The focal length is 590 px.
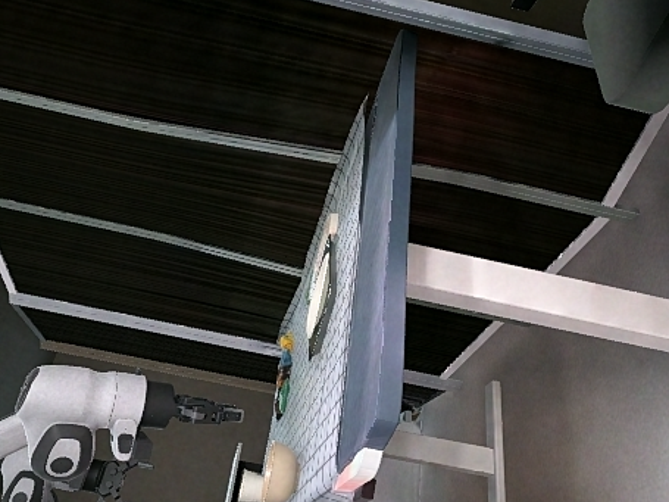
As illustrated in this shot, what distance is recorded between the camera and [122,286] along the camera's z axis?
6.739 ft

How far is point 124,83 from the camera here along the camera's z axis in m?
1.288

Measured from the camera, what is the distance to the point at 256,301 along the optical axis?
6.639 ft

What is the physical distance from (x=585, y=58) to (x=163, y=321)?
1.791 metres

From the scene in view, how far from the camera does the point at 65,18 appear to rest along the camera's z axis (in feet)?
4.014

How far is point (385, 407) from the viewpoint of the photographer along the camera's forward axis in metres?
0.624

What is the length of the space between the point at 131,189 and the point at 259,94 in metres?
0.511

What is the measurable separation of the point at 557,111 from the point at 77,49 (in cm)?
107.0

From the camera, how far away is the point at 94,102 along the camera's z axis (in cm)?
130.6

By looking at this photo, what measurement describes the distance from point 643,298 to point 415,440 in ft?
3.290

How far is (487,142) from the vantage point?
54.60 inches

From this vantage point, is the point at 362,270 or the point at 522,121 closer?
the point at 362,270

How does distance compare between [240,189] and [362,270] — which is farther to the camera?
[240,189]

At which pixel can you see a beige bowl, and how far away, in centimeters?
(277, 495), 102.6 centimeters

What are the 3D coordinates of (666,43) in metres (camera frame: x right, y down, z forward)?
(0.359, -0.225, 0.654)

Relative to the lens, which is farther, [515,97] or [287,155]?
[287,155]

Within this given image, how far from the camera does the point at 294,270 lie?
1807mm

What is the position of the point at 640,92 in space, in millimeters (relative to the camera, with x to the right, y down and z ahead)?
(351, -182, 693)
